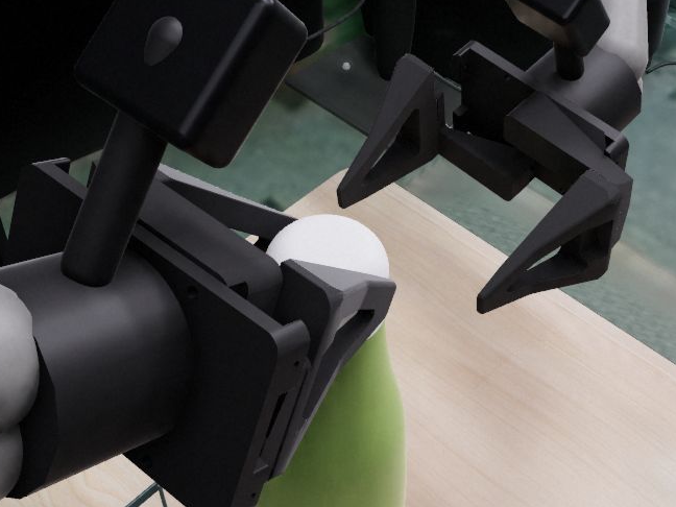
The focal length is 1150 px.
Q: what is distance of point (412,179) to the camera
In millimeters, please. Digits only.
A: 1966
Q: Depth to point (14,442), please. In millimeters, please. Digits only.
A: 280
Q: I'd like the distance from the camera to point (230,141). In millimeters, please. Digits only.
A: 279
Q: Checking: how far is point (665,81) from my camera right now (millimeters)? Digits only.
A: 2147
Q: From this vantage point, how far off is point (93,345) (millimeters)? Digits only.
A: 283
Q: Between point (660,130) and point (45,289), which is nearer the lens?
A: point (45,289)
